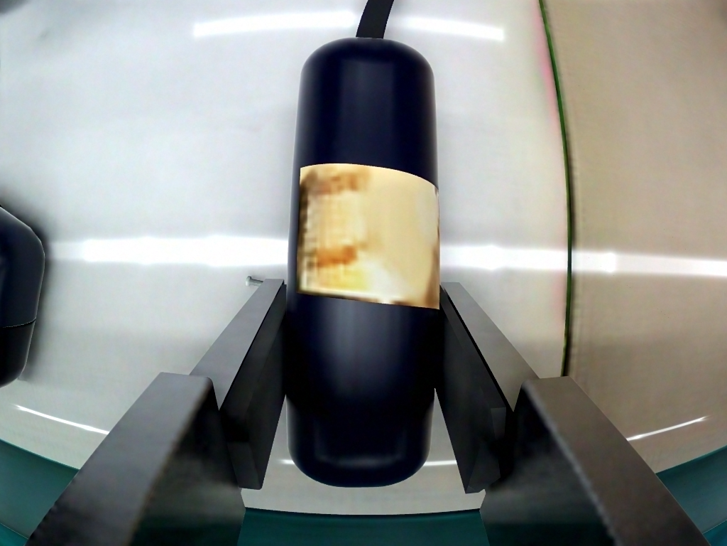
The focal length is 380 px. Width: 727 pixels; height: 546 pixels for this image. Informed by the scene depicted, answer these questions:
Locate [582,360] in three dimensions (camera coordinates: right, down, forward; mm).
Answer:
(70, 28, 104)

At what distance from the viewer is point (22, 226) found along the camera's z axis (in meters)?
0.087

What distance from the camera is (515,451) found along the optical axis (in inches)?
1.47

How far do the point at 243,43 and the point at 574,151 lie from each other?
0.110 metres

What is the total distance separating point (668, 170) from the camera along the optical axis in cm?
10.4

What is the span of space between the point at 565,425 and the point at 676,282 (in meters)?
0.122

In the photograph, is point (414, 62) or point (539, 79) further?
point (539, 79)

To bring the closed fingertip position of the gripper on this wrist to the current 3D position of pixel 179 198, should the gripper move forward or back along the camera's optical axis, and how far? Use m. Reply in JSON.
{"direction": "forward", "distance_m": 0.019}

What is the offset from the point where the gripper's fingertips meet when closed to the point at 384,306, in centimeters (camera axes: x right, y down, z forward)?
(0.3, -0.4, -2.5)

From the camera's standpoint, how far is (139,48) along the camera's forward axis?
9.9 cm

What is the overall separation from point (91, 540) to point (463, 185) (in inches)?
4.21

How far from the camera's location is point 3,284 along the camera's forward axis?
77 mm

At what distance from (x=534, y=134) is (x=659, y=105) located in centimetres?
6.5

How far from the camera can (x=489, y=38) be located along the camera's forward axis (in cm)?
10.2

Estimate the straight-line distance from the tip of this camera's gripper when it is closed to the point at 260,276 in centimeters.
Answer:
3.6

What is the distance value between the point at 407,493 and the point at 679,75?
193 millimetres

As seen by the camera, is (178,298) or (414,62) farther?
(178,298)

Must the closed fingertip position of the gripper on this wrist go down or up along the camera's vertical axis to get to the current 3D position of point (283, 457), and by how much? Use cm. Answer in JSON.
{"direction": "down", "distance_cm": 4.6}

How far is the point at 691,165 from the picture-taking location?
104mm

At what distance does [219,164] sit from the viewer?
10.1cm

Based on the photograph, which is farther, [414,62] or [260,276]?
[260,276]

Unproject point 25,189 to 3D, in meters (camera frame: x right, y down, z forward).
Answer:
(-0.126, -0.031, 0.099)

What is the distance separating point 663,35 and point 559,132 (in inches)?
3.50

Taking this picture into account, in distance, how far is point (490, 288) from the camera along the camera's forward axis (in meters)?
0.103

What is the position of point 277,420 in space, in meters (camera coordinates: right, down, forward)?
(-0.014, 0.024, 0.056)
